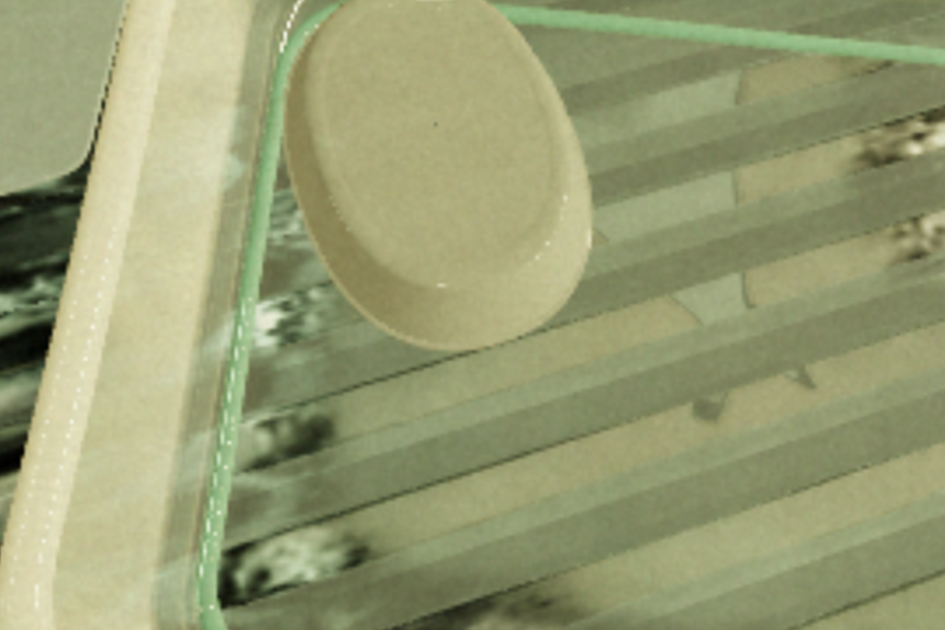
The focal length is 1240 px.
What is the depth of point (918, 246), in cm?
22.8
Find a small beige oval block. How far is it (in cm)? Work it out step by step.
Location: (379, 208)
Opposite edges: (301, 211), (570, 121)
Span in pixels = √((570 − 301)² + (211 − 121)²) = 284 px
True span ≈ 4.9 cm
Distance = focal length × true span ÷ span in pixels = 1240 × 4.9 ÷ 284 = 21.4 cm
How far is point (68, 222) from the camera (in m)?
0.226
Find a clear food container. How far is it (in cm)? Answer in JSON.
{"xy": [148, 386], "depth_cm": 18.3}
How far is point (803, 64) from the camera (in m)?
0.245
